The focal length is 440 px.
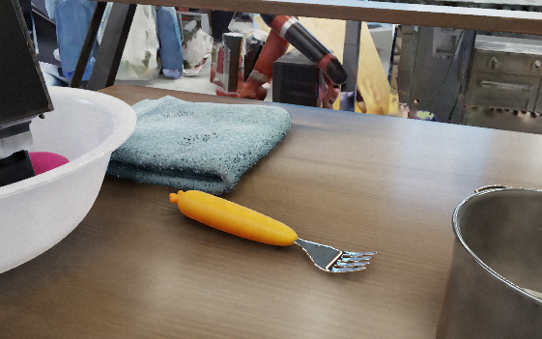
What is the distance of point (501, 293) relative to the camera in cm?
15.3

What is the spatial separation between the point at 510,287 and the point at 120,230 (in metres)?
0.24

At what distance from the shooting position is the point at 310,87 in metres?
1.78

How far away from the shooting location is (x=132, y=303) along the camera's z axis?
9.35 inches

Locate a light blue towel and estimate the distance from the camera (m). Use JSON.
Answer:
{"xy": [200, 135], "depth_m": 0.391}

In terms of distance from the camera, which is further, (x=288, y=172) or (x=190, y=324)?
(x=288, y=172)

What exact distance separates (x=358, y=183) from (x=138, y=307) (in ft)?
0.65

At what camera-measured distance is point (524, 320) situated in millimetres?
148

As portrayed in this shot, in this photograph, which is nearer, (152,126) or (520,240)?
(520,240)

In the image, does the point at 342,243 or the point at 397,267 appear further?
the point at 342,243

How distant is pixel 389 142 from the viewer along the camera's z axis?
1.472 feet

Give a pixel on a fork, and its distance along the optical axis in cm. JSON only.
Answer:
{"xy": [206, 207], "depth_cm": 29.4}

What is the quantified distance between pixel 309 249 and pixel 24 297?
0.15 metres

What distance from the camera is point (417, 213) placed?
12.52 inches

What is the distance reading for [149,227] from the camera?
304mm

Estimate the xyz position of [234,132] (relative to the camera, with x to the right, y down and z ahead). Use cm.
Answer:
(-3.2, -3.3, 39.0)

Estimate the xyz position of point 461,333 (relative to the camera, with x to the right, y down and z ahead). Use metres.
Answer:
(0.079, 0.068, 0.178)

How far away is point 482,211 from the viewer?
211 millimetres

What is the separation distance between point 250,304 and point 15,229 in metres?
0.12
